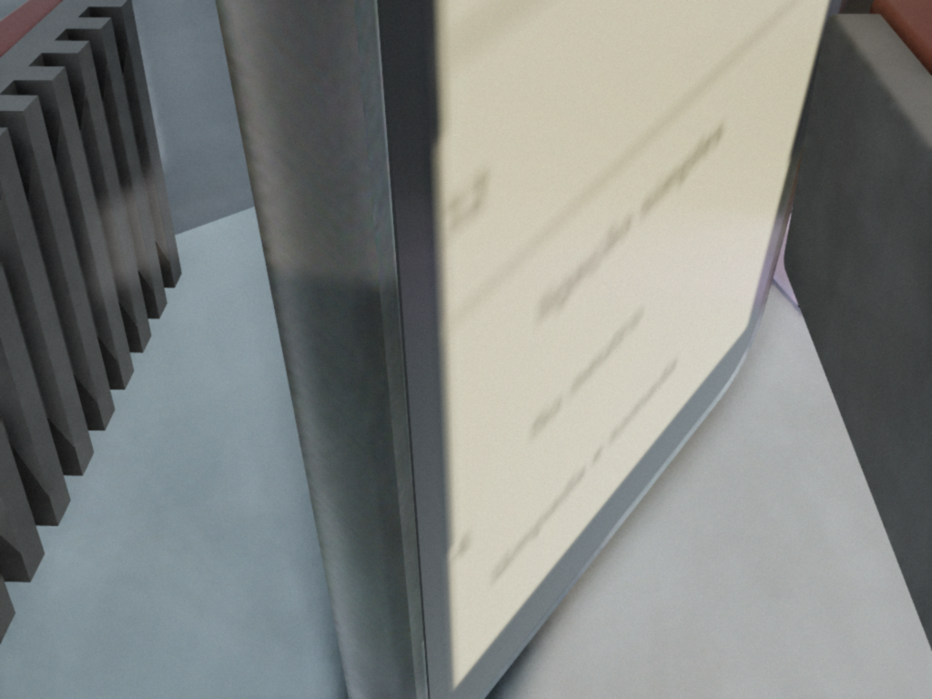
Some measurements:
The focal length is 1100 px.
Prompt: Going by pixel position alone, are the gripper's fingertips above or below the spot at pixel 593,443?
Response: above

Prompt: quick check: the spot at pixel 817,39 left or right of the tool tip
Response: right

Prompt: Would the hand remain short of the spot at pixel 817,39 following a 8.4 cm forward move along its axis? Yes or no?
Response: no

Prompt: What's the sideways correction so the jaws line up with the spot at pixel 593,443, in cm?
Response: right 1.2 cm

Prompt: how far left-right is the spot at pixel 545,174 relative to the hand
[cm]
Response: right 0.5 cm

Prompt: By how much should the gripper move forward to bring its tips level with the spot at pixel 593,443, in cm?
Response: ~2.5 cm

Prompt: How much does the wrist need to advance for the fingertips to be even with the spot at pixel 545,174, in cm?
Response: ~0.6 cm

